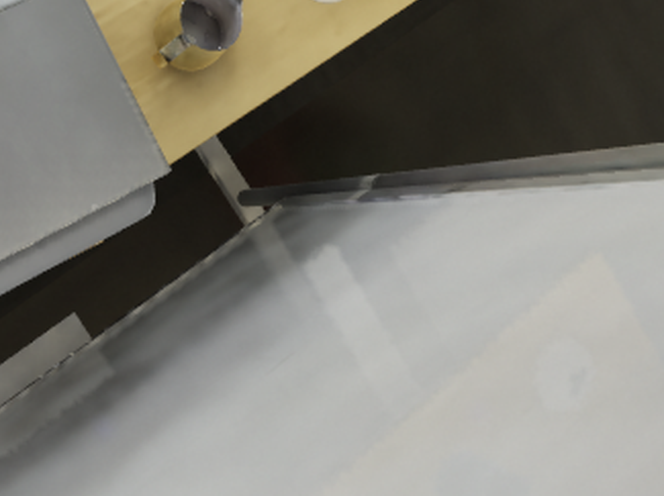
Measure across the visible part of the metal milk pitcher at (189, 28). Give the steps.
Actual size: about 9.3 cm
Edge pixels: (155, 26), (240, 32)
Apparent size = sqrt((240 - 155)^2 + (32 - 26)^2) = 85 px
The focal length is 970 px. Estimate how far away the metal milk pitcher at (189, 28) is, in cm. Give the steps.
Depth = focal length * actual size / apparent size = 970 * 9.3 / 85 = 106.1 cm
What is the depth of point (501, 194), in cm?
100.9
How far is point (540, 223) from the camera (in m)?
0.883
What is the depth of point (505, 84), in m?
2.099
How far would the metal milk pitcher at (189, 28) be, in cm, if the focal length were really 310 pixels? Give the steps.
Depth = focal length * actual size / apparent size = 310 * 9.3 / 85 = 33.9 cm
